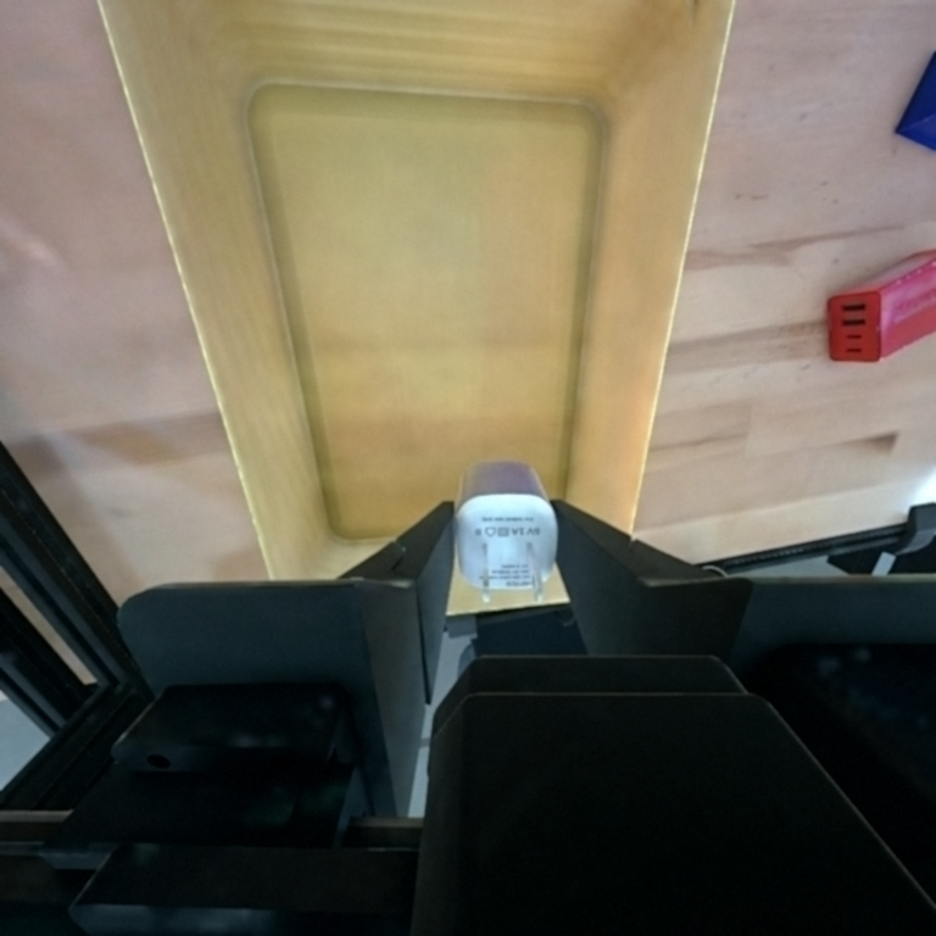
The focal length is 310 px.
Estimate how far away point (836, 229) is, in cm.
18.8
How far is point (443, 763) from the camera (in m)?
0.018
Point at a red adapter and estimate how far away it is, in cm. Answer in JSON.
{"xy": [886, 316], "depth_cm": 18.2}
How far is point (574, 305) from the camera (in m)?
0.183
